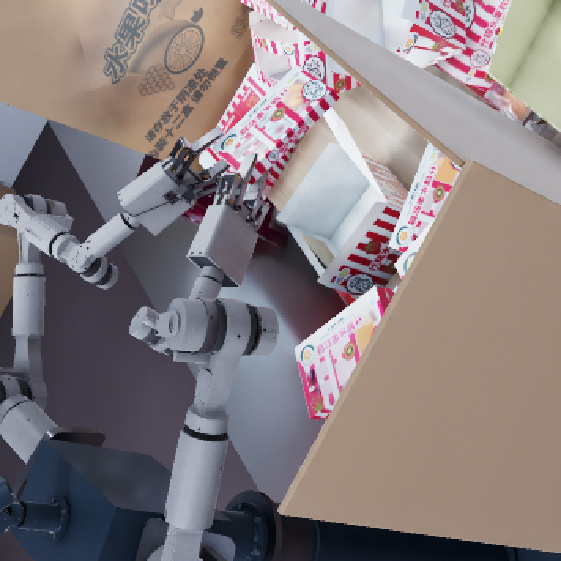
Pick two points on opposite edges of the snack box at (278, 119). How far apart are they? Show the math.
True size ≈ 20.3 cm
Edge pixels: (231, 167), (318, 80)
Apparent size = √((318 − 231)² + (167 − 80)²) = 123 px
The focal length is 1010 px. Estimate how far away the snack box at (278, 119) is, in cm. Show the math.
Distance from the camera = focal length × true size / apparent size = 1010 × 20.3 / 123 = 166.7 cm
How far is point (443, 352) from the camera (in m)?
0.962
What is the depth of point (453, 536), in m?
1.084
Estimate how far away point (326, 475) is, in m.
0.949
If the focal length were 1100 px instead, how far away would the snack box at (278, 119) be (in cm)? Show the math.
Distance from the camera = focal length × true size / apparent size = 1100 × 20.3 / 123 = 181.5 cm
